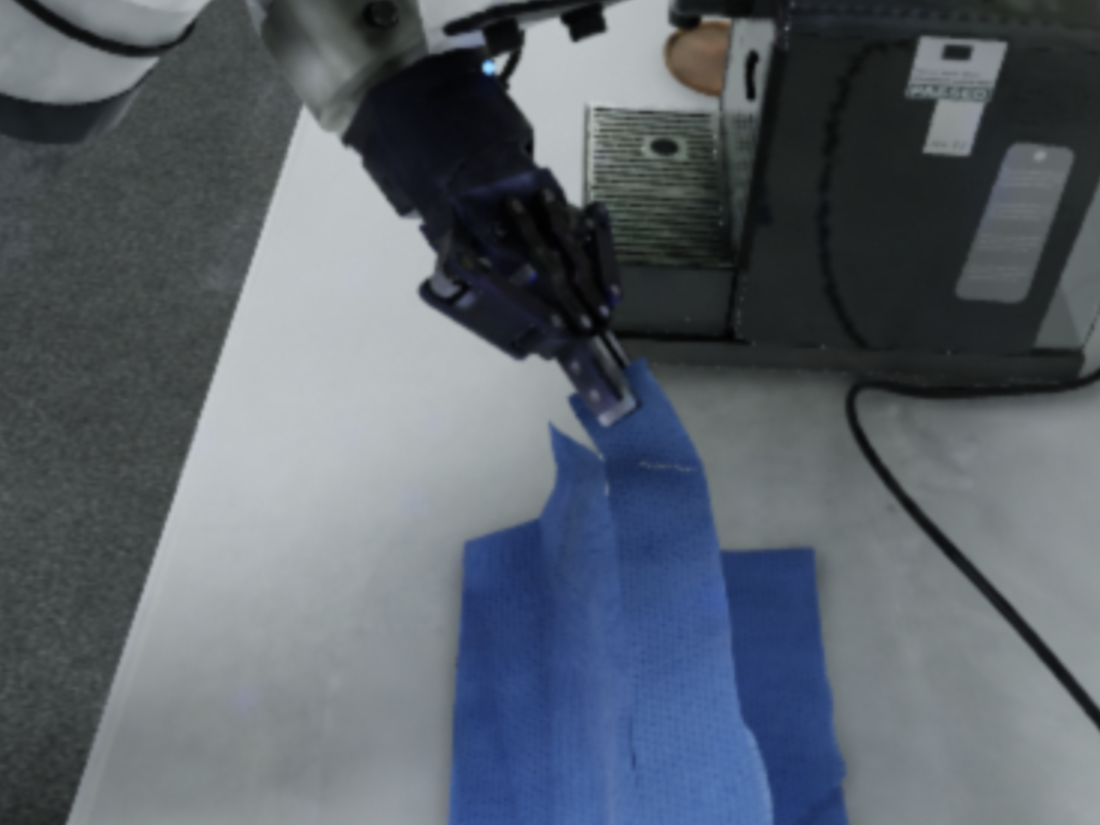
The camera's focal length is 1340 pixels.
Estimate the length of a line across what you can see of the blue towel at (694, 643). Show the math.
Real size ≈ 18.9 cm
Edges: (459, 643), (824, 643)
Size in pixels = 824 - 459 = 365 px
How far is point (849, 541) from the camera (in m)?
0.754
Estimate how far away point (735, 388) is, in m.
0.827
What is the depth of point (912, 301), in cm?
79.6
